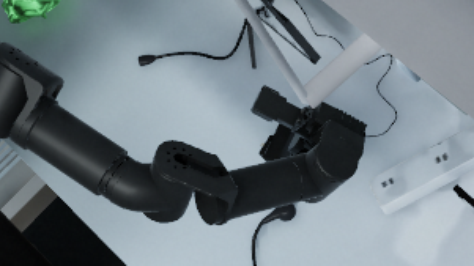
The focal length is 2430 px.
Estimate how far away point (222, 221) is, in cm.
379.6
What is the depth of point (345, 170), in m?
3.835
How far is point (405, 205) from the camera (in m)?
4.094
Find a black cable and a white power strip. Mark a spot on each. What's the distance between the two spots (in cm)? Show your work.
Black cable: pixel (144, 62), depth ≈ 440.0 cm
White power strip: pixel (407, 191), depth ≈ 407.2 cm
Gap in the image plane ≈ 50.3 cm
Depth gap = 440.0 - 407.2 = 32.8 cm
Total distance = sqrt(gap in the image plane^2 + depth gap^2) = sqrt(50.3^2 + 32.8^2) = 60.0 cm
